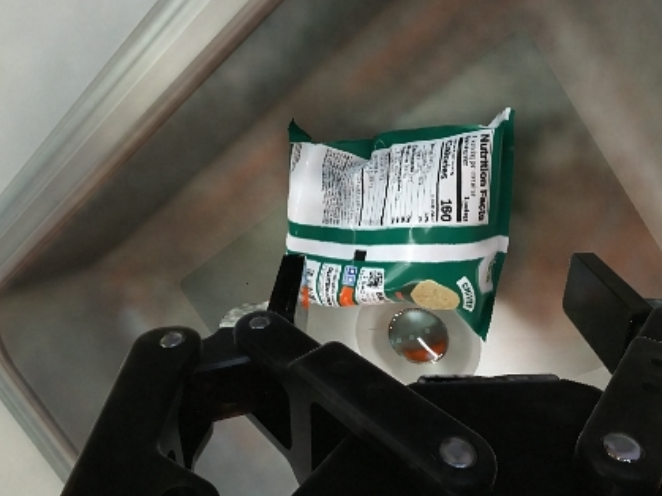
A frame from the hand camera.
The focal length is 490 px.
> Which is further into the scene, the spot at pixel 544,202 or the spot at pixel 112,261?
The spot at pixel 112,261 is farther.
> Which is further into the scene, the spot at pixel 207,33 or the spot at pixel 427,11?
The spot at pixel 427,11 is farther.
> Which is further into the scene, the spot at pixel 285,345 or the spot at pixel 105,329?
The spot at pixel 105,329 is farther.
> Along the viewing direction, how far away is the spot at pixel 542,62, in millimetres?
Roughly 260 mm.
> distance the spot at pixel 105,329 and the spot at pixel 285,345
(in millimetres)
Roughly 348 mm.
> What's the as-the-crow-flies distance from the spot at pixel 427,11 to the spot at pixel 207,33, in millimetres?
Close to 123 mm.
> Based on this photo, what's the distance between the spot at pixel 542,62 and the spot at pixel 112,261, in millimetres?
Just about 339 mm.
